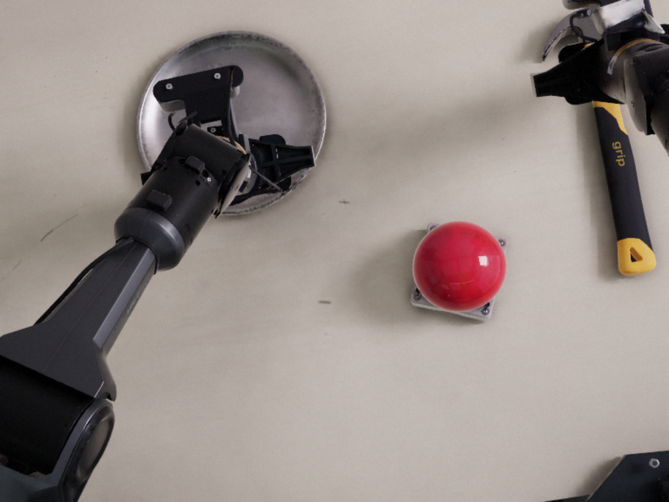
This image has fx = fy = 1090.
<question>How far is it from point (x=566, y=276) over to point (x=44, y=444), in cm? Tell me briefly.</question>
<answer>58.0 cm or so.</answer>
<question>camera to the red button at (x=478, y=268) distance pls
I need it in cm. Tell me briefly.</question>
<answer>That's 102.6 cm.</answer>
<question>Report the depth value at point (x=566, y=276). I need it in cm. Tell me briefly.</question>
<answer>108.9 cm, roughly.</answer>
<question>please estimate depth for point (x=487, y=223)
I need it in cm. Tell me briefly.</question>
<answer>The depth is 110.8 cm.</answer>
<question>distance from camera to point (x=44, y=444), in cm? Tell me briefly.</question>
<answer>About 70.2 cm.</answer>
<question>Give the depth of point (x=429, y=298) relative to the camera. I need it in cm. Tell me briefly.</question>
<answer>Point (x=429, y=298) sits about 105.1 cm away.</answer>
